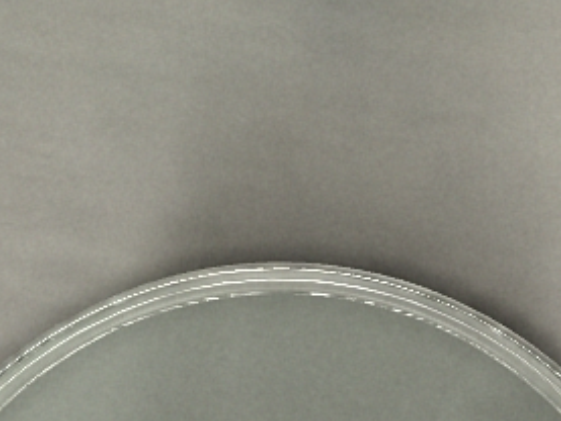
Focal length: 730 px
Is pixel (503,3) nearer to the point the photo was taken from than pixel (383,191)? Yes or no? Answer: no
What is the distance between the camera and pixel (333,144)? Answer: It's roughly 27.6 cm from the lens.
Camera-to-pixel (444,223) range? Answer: Roughly 25.8 cm from the viewpoint.
